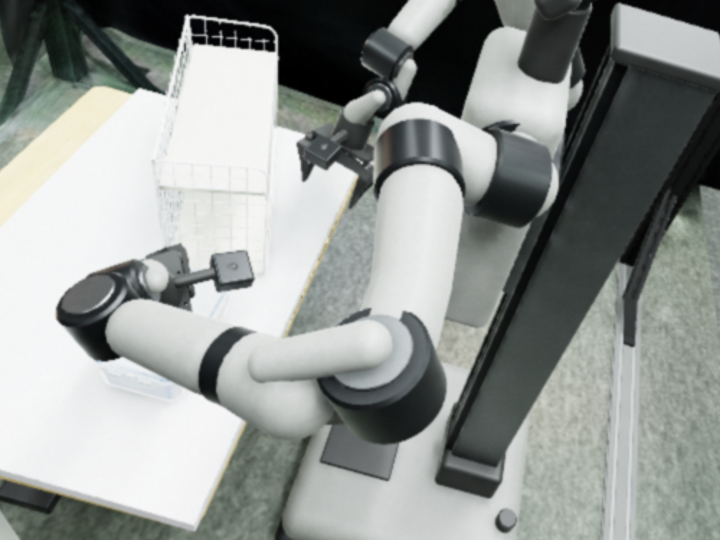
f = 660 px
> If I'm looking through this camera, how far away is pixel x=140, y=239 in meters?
1.20
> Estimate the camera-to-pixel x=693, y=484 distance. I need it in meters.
1.66
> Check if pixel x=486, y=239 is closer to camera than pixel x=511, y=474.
yes
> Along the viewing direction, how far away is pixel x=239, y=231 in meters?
1.22
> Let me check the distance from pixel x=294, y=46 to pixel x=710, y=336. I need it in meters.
1.66
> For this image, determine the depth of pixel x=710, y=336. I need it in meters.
1.99
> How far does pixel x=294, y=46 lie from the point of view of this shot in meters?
2.23
